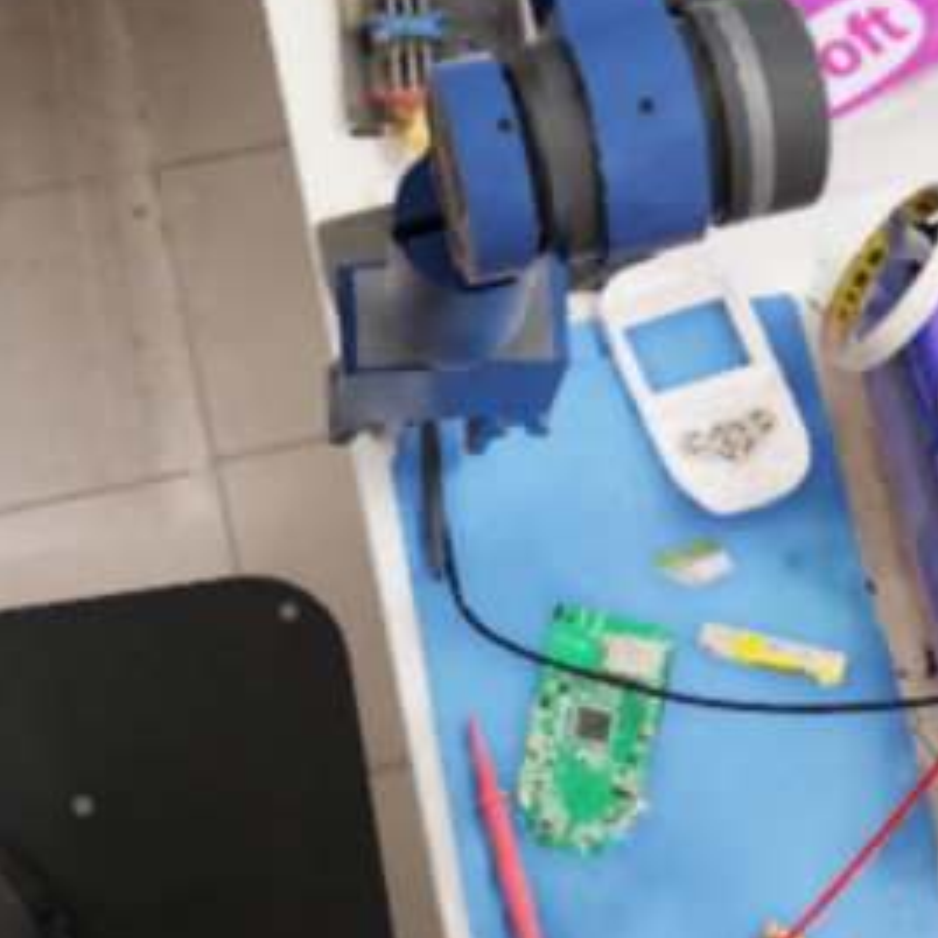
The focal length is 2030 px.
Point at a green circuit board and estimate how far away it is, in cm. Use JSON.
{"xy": [586, 761], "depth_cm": 87.2}
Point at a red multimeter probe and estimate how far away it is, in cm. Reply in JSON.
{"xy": [516, 890], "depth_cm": 84.5}
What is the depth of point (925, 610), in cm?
89.7
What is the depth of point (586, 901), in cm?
85.4
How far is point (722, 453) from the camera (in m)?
0.914
